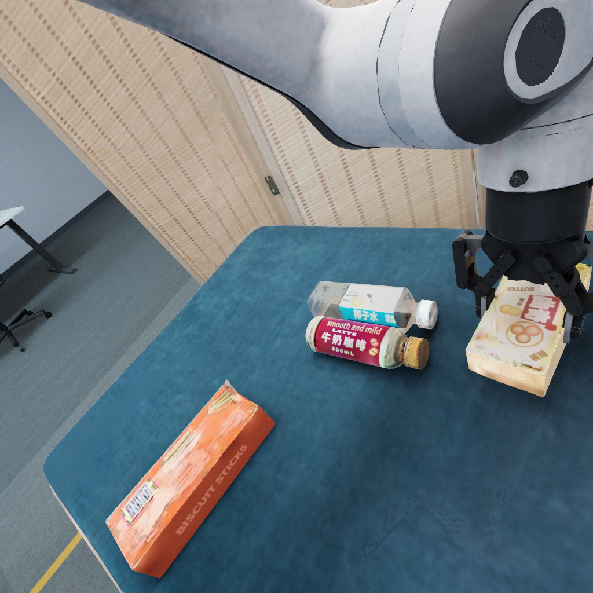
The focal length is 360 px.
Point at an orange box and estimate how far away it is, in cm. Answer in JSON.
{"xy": [165, 507], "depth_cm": 42.9}
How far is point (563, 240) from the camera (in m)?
0.299
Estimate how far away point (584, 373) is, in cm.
39.1
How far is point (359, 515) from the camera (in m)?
0.385
